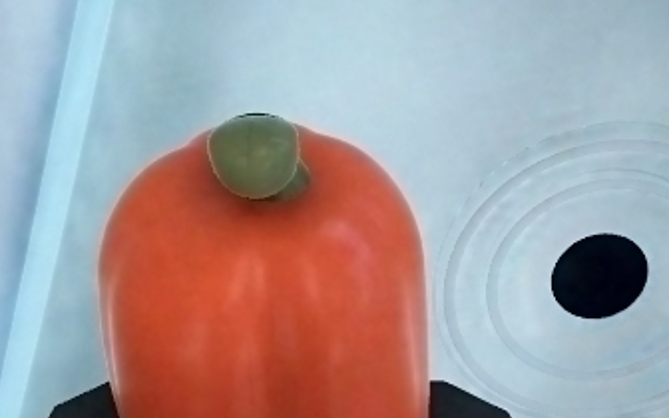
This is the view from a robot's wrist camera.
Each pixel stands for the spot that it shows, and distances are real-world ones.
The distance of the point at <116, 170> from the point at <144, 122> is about 1 cm.
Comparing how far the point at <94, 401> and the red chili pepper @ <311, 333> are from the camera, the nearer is the red chili pepper @ <311, 333>.
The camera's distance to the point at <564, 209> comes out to 22 cm.
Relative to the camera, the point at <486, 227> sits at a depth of 22 cm.
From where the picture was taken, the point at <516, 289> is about 23 cm away.
